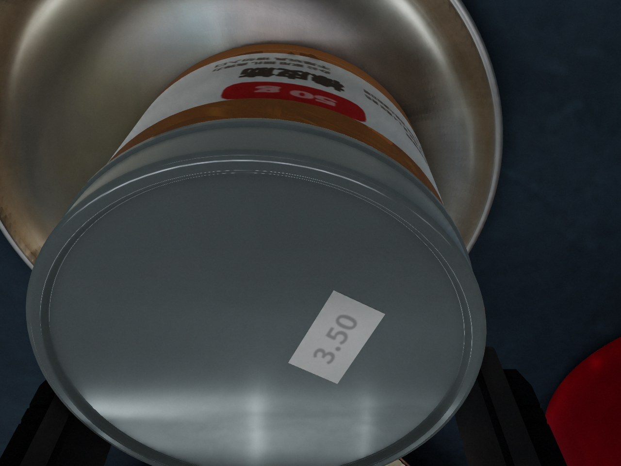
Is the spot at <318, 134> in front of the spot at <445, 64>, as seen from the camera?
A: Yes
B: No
A

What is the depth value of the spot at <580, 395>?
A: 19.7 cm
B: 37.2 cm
A

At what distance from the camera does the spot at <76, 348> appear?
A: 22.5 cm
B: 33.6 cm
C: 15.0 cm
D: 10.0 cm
D

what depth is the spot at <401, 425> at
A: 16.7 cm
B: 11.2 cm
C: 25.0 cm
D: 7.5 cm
B

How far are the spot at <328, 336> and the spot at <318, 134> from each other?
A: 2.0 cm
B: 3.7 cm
B

